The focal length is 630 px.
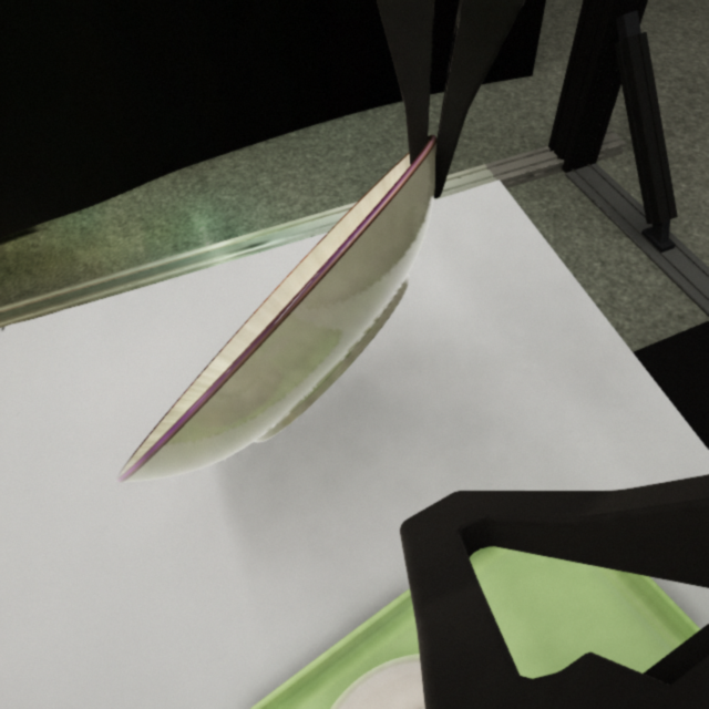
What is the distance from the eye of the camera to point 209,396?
178 millimetres

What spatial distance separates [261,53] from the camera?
1.44 metres

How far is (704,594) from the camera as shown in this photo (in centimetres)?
30.6

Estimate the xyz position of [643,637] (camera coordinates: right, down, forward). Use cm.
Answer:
(13.4, 13.2, 29.5)

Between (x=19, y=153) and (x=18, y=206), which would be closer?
(x=19, y=153)

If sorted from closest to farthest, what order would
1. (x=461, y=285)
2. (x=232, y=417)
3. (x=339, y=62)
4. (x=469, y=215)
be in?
(x=232, y=417)
(x=461, y=285)
(x=469, y=215)
(x=339, y=62)

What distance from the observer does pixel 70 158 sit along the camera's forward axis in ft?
4.56

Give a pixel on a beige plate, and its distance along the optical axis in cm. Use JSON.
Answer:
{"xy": [340, 286], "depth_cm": 18.2}

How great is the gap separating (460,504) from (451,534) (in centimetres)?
1.1

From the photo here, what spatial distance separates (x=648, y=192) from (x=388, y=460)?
44.64 inches

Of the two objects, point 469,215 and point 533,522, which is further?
point 469,215

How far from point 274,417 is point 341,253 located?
6.2cm

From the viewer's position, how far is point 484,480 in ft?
1.14

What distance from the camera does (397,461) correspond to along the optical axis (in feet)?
1.17

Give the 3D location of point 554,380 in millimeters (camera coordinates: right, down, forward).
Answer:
(121, 16, 382)

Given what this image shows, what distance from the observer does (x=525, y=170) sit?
144.1cm

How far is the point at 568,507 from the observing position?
0.10 meters

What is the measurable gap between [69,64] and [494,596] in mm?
1343
